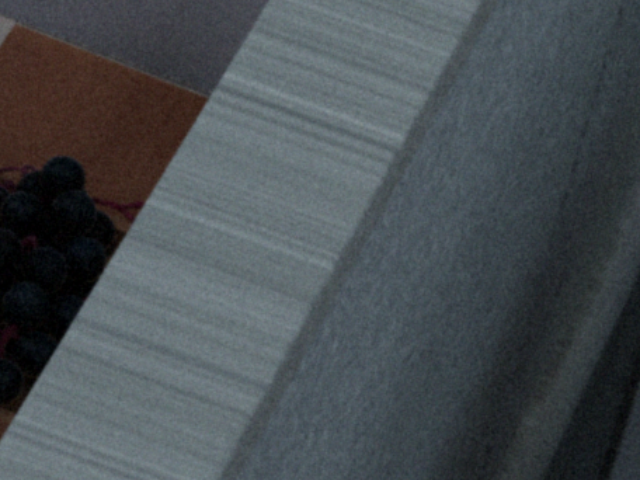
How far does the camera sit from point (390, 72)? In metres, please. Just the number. 1.47
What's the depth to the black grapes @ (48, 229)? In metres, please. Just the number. 2.33
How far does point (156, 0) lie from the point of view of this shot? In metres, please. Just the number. 2.49
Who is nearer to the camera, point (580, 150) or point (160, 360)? point (160, 360)
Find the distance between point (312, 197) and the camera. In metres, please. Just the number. 1.42
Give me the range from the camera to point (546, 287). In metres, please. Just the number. 2.19
